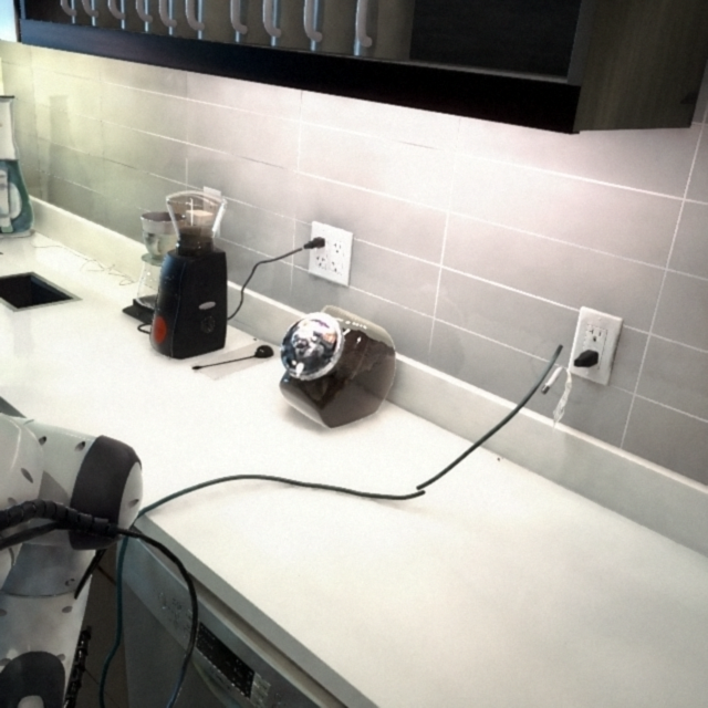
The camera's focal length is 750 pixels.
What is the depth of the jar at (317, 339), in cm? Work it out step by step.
True size ≈ 13.0 cm
Opposite edges: (287, 370), (337, 320)
Size in the image = √((337 - 287)² + (370 - 320)²) = 71 px
Depth = focal length × true size / size in the image = 750 × 13.0 / 71 = 137.3 cm
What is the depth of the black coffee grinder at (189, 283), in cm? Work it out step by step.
True size ≈ 33.6 cm
Opposite edges: (187, 358), (193, 204)
Size in the image = √((193 - 187)² + (358 - 204)²) = 154 px
Depth = focal length × true size / size in the image = 750 × 33.6 / 154 = 163.6 cm
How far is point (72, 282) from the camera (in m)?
2.060
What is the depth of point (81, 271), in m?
2.155
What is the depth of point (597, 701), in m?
0.872
